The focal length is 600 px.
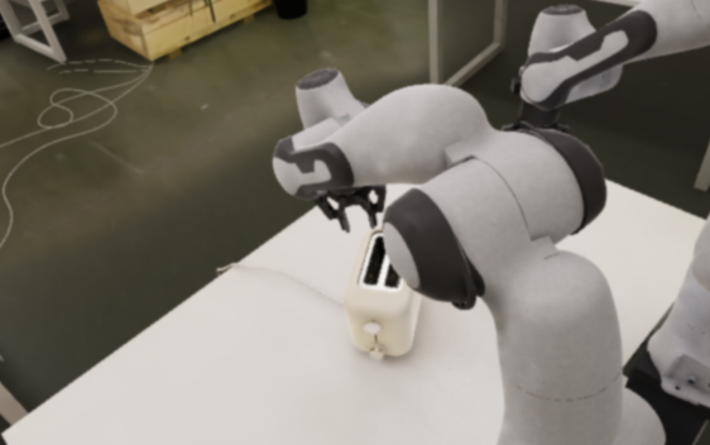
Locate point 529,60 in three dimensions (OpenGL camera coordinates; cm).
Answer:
(29.8, 27.7, -103.4)

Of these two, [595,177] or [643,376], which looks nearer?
[595,177]

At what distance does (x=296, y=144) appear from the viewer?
872 millimetres

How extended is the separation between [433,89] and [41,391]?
7.066 feet

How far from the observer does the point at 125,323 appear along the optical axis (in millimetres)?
2387

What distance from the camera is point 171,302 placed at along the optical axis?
2.440m

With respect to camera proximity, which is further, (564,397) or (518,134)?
(518,134)

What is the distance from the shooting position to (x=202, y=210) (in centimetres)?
284.3

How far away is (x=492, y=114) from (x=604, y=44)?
7.552 feet

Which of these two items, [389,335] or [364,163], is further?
[389,335]

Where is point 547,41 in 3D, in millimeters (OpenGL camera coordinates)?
(345, 325, -1088)

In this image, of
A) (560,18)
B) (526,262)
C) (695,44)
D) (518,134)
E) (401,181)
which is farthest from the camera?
(560,18)

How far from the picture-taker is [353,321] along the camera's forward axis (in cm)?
118.7

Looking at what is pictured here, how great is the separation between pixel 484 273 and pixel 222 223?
2.350 metres

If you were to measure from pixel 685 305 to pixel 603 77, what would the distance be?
15.91 inches

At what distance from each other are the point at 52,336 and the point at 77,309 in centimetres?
14.8

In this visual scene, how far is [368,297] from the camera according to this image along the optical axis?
116.6 centimetres

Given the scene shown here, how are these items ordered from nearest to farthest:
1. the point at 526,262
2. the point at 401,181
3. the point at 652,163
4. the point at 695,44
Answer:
the point at 526,262 → the point at 401,181 → the point at 695,44 → the point at 652,163

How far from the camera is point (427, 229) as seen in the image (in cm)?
52.0

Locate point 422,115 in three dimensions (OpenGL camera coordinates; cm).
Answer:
(6.5, 10.3, -57.9)

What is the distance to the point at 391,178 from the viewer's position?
0.690 meters

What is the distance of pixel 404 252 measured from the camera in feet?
1.749

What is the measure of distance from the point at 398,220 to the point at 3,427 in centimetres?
214.3
